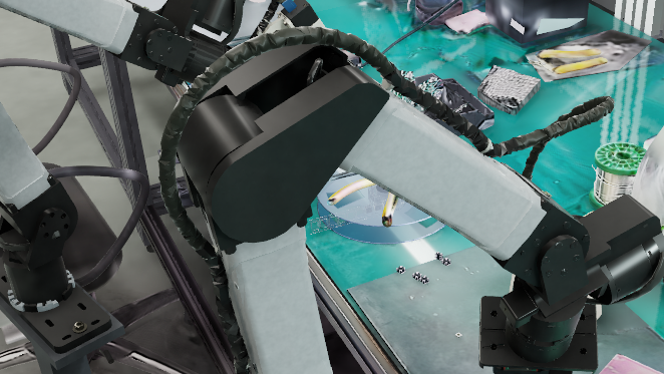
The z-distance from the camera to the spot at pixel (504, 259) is 70.9 centimetres.
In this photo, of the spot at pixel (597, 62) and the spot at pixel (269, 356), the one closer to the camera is the spot at pixel (269, 356).
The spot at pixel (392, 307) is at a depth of 108.6 centimetres.
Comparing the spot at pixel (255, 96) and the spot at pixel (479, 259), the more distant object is the spot at pixel (479, 259).
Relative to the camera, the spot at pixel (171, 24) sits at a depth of 105.4 centimetres.
